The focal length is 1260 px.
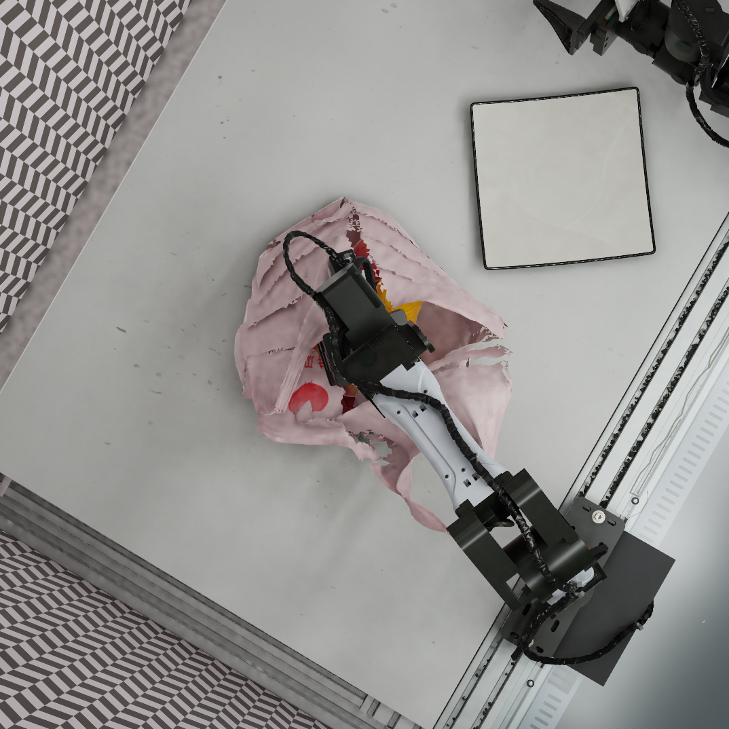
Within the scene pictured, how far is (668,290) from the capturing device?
1.588 metres

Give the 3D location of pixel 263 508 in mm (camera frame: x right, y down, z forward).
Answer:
(-128, 183, 1599)

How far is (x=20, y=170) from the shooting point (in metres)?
1.439

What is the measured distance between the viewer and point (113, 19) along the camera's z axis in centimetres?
146.1

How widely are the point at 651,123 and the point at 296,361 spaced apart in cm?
56.9

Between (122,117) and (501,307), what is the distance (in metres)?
0.551

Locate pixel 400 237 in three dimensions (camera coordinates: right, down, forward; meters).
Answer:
(0.044, -0.155, 1.536)

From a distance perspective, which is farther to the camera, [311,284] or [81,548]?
[81,548]

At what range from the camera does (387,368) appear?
4.121 feet

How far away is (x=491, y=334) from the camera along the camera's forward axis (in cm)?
151.9

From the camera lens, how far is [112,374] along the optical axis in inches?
63.76

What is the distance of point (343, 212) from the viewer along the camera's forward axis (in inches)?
61.01

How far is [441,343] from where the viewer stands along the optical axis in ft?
5.242

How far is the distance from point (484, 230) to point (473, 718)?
61.2 cm

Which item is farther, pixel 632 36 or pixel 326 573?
pixel 326 573

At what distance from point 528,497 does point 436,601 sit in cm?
48.7
